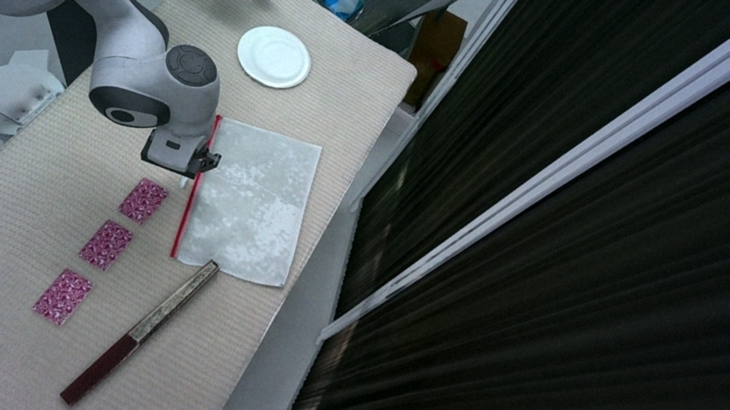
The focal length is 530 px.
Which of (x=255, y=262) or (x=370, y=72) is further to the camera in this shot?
(x=370, y=72)

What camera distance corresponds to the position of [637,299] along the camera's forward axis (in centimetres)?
45.4

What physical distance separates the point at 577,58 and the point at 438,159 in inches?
19.12

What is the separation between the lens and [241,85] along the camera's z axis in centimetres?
120.7

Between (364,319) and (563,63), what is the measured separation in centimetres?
78.8

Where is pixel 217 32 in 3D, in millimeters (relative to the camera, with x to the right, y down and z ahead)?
(-342, -402, 1241)

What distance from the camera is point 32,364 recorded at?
879 mm

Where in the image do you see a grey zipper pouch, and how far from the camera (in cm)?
(252, 205), 110.4 cm

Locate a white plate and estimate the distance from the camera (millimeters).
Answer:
(263,52), 1256 millimeters

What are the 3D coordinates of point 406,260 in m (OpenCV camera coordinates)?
(0.097, 0.128, 1.238)

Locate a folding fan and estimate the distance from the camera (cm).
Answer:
(207, 272), 100.1 cm

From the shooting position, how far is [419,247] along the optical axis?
3.878 feet

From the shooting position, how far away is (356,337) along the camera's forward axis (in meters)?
1.313

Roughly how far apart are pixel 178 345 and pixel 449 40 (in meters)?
1.671

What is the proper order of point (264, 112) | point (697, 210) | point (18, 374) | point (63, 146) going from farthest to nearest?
point (264, 112), point (63, 146), point (18, 374), point (697, 210)

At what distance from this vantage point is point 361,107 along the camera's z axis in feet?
4.247

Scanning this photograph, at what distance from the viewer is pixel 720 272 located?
0.387 m

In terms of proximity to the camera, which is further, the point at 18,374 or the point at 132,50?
the point at 18,374

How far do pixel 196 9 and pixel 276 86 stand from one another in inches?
10.40

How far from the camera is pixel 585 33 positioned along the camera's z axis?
2.581 ft

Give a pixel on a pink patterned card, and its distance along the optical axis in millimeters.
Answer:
[143, 198], 1038 millimeters
